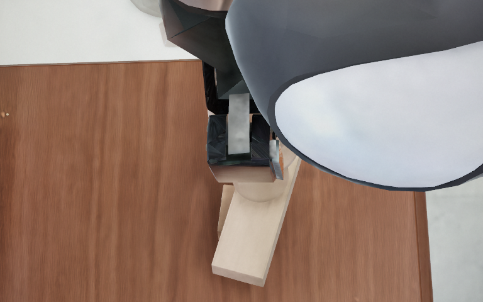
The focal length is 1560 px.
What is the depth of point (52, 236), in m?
0.900
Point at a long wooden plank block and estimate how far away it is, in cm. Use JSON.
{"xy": [238, 257], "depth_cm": 84.3}
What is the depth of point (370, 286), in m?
0.880
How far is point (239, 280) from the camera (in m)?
0.851
